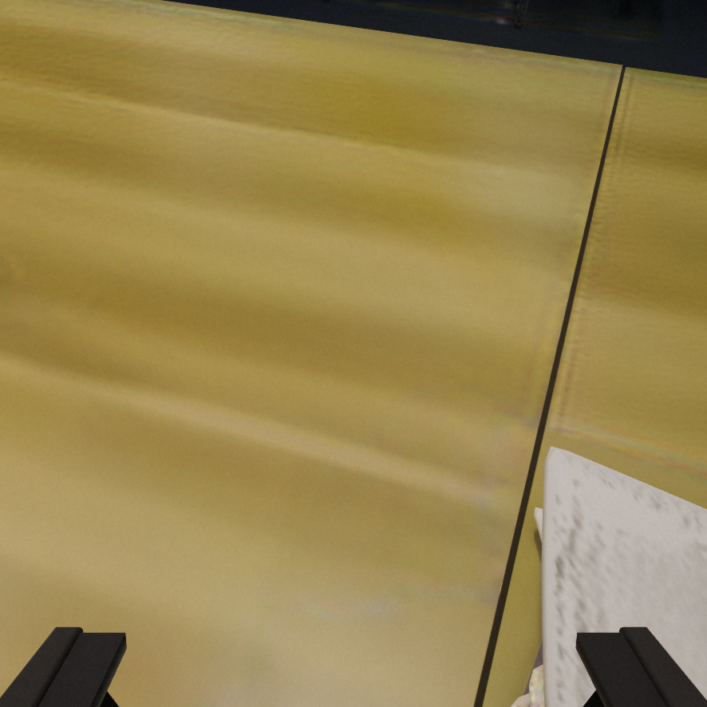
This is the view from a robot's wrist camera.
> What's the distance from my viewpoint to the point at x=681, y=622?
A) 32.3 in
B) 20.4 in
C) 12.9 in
C) 12.9 in
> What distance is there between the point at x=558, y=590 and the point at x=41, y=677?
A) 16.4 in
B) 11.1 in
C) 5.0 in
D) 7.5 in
B) 11.1 in
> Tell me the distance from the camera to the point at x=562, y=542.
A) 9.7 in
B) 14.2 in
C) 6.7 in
B) 14.2 in
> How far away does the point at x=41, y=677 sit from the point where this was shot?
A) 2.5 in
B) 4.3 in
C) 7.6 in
B) 4.3 in
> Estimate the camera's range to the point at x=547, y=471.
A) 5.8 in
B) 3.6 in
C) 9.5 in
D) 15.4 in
D) 15.4 in
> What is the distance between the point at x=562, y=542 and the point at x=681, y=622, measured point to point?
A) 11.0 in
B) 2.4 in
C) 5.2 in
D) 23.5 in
B) 2.4 in
